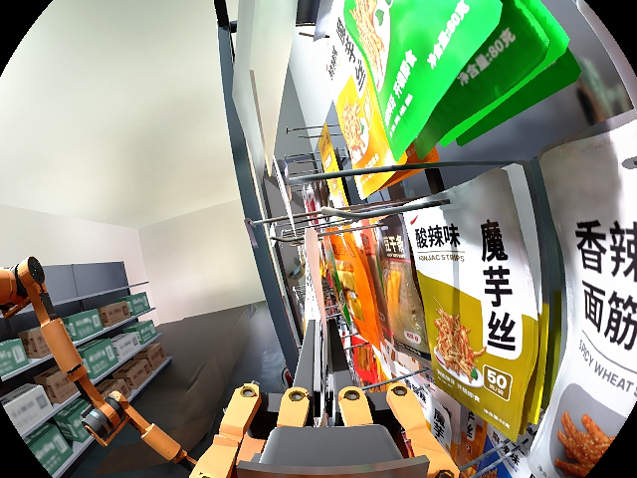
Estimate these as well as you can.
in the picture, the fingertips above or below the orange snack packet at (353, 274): below
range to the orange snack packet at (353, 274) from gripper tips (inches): 12
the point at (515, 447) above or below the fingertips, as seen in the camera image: below
